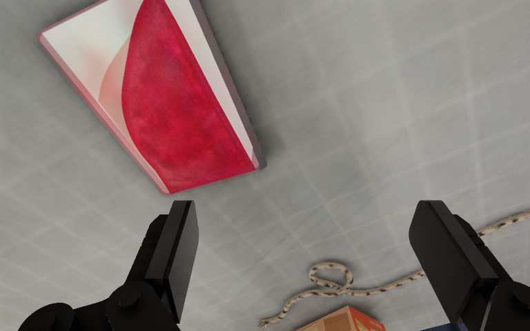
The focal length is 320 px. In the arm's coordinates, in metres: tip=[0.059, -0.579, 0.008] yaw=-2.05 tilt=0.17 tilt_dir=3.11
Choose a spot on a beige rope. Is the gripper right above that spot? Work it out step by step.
Beige rope: pixel (374, 291)
Spot straight below the gripper: (280, 98)
Error right in the picture ≈ 0.115 m
Error up in the picture ≈ -0.250 m
Picture right, in the arm's axes = (cos(yaw), sin(yaw)) = (cos(-2.05), sin(-2.05)) = (-0.461, -0.887)
Picture up, in the arm's axes = (-sin(yaw), cos(yaw)) = (0.887, -0.461)
Move = error right × picture right + error up × picture up = 0.115 × (-0.461, -0.887) + (-0.250) × (0.887, -0.461) = (-0.275, 0.013) m
Goal = tip + move = (0.059, -0.579) + (-0.275, 0.013) = (-0.216, -0.566) m
Distance to move = √((-0.275)² + 0.013²) = 0.275 m
Lined up (within 0.02 m)? 0.275 ≥ 0.02, so no
